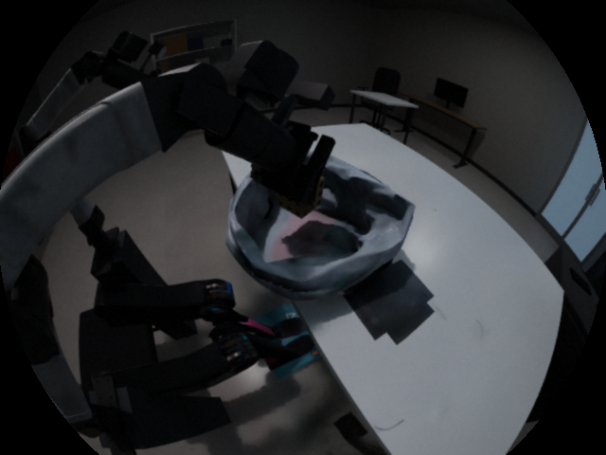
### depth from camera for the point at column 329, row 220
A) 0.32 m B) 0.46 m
B) 0.46 m

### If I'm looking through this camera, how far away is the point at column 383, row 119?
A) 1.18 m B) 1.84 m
B) 1.84 m

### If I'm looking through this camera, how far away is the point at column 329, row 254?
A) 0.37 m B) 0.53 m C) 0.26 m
A) 0.37 m

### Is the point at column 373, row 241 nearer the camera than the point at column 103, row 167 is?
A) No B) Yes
A) No

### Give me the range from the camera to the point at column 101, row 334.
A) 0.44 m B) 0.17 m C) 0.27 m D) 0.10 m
A) 0.44 m

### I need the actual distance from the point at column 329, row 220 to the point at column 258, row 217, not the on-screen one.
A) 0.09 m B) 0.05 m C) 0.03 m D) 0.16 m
D) 0.16 m

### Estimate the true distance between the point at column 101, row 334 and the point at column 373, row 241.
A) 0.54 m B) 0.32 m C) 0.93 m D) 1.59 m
C) 0.93 m

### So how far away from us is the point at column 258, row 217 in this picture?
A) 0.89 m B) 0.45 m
B) 0.45 m

